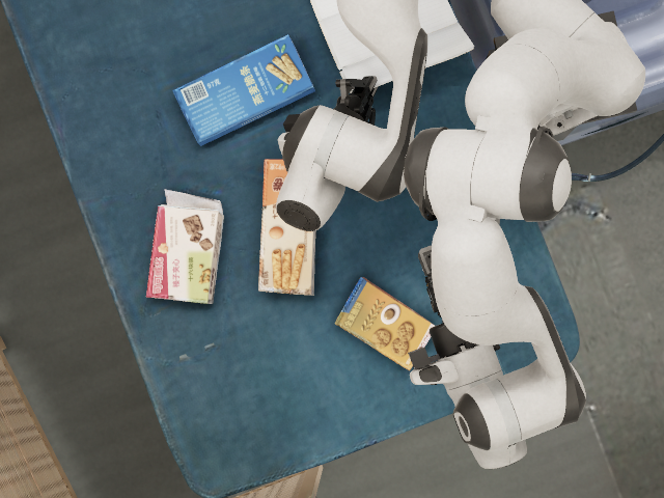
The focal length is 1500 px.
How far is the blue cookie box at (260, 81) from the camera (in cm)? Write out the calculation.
True size ≈ 21.4 cm
Edges: (185, 118), (302, 62)
Size in the image = √((302 − 185)² + (118 − 62)²) = 130 px
Distance from the camera = focal length × true size ÷ size in the image = 1500 × 21.4 ÷ 130 = 246.9 cm
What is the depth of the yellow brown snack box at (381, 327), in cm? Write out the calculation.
True size ≈ 8.9 cm
Edges: (370, 346), (399, 300)
Size in the image = √((399 − 370)² + (346 − 300)²) = 54 px
Distance from the camera = focal length × true size ÷ size in the image = 1500 × 8.9 ÷ 54 = 247.2 cm
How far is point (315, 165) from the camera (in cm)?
213.5
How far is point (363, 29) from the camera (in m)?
2.030
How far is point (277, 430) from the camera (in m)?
2.484
